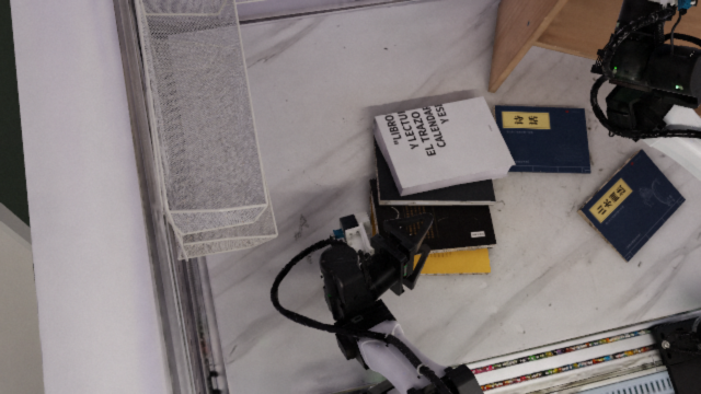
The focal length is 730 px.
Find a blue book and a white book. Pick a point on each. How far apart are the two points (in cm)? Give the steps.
Blue book: at (625, 203), depth ≈ 137.5 cm
White book: at (421, 159), depth ≈ 128.1 cm
Difference across the image ≈ 40.3 cm
Depth difference = 137.5 - 128.1 = 9.4 cm
Distance = √(difference across the image² + depth difference²) = √(40.3² + 9.4²) = 41.4 cm
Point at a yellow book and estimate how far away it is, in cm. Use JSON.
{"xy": [464, 262], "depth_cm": 129.6}
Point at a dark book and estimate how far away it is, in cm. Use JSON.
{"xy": [468, 192], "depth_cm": 130.2}
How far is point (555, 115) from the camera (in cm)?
141.0
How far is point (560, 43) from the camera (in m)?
1.221
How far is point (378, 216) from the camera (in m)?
1.279
